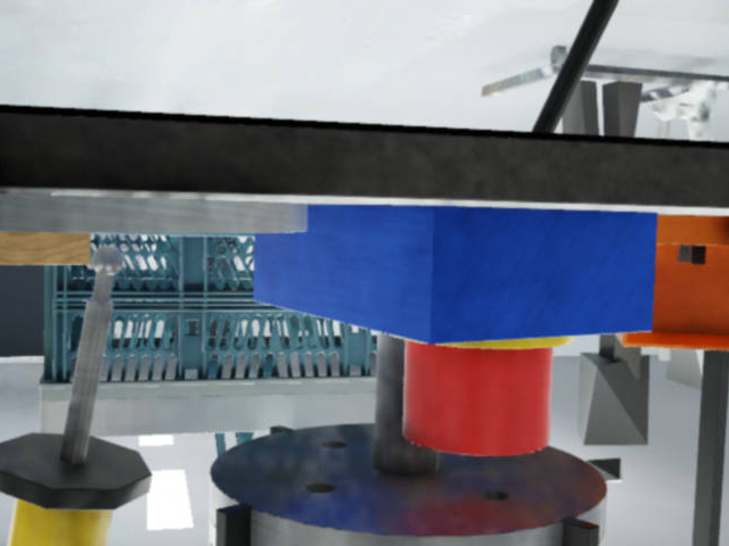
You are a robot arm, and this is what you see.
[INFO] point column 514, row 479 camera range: 34.8 cm
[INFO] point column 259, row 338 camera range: 60.5 cm
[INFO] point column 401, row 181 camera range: 19.4 cm
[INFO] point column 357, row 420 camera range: 61.9 cm
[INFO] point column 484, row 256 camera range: 27.2 cm
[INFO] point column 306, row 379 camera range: 60.8 cm
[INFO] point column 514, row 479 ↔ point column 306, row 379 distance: 27.7 cm
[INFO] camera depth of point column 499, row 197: 20.0 cm
